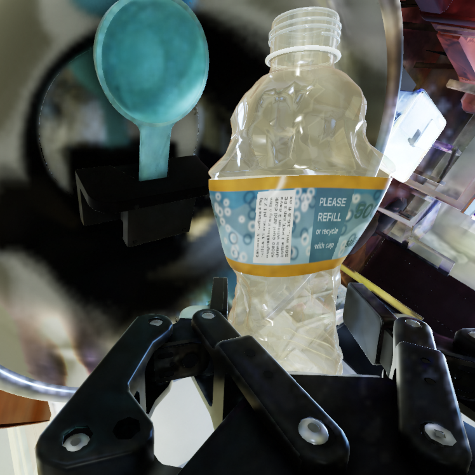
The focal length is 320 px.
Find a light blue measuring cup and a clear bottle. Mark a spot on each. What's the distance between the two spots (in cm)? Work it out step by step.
Light blue measuring cup: at (139, 66), depth ≈ 21.3 cm
Clear bottle: at (303, 188), depth ≈ 12.2 cm
Offset across the image ≈ 12.9 cm
Depth offset = 21.3 - 12.2 = 9.1 cm
Distance = sqrt(offset across the image^2 + depth offset^2) = sqrt(12.9^2 + 9.1^2) = 15.8 cm
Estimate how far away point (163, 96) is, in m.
0.226
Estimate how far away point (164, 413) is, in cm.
185.8
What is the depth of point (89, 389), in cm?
7.9
